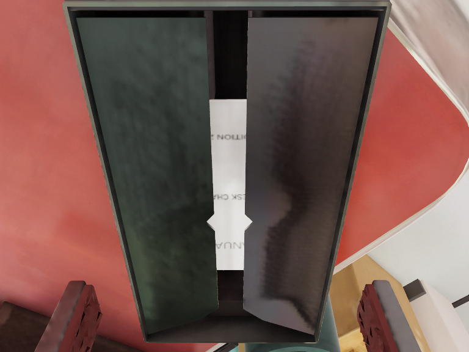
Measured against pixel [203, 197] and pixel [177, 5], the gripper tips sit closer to pixel [203, 197].
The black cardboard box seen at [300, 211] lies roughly 5.6 cm from the fingertips.
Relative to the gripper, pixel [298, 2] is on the right.
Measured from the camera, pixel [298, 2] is 11.3 cm away.
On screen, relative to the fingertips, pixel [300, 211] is higher.
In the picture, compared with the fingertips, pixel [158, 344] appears lower.
